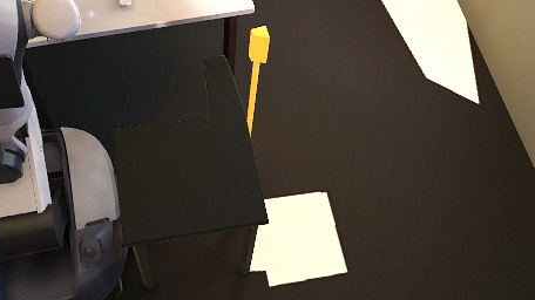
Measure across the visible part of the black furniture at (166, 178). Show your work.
True size ≈ 45.0 cm
Edge pixels: (118, 189), (255, 159)
Size in pixels = √((255 - 118)² + (189 - 159)²) = 140 px
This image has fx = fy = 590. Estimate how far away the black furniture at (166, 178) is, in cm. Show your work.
Depth = focal length · true size / size in pixels = 590 · 45.0 / 140 = 189.6 cm
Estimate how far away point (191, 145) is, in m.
1.933
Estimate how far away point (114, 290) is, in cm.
218.4
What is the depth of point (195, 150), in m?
1.925
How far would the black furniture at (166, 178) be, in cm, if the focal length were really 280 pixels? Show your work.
Depth = focal length · true size / size in pixels = 280 · 45.0 / 140 = 90.0 cm
